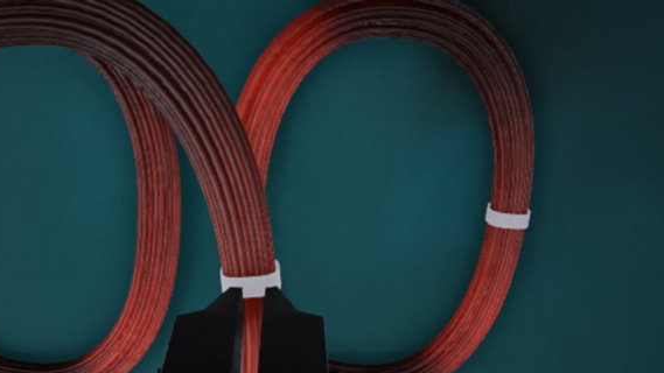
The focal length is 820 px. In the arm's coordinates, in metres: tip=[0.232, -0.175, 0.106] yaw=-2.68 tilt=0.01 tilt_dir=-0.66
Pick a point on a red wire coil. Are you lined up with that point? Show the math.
Red wire coil: pixel (507, 129)
Where the gripper would land: (263, 184)
Error right in the image ≈ 0.079 m
Error up in the image ≈ 0.020 m
Image right, in the arm's axes = (cos(yaw), sin(yaw)) = (cos(-2.68), sin(-2.68)) = (-0.895, -0.445)
Image up, in the arm's axes = (-sin(yaw), cos(yaw)) = (0.445, -0.895)
Move = error right × image right + error up × image up = 0.079 × (-0.895, -0.445) + 0.020 × (0.445, -0.895) = (-0.062, -0.053) m
Target = tip + move = (0.232, -0.175) + (-0.062, -0.053) = (0.170, -0.228) m
Length of the move = √((-0.062)² + (-0.053)²) = 0.082 m
Lined up (within 0.02 m)? 0.082 ≥ 0.02, so no
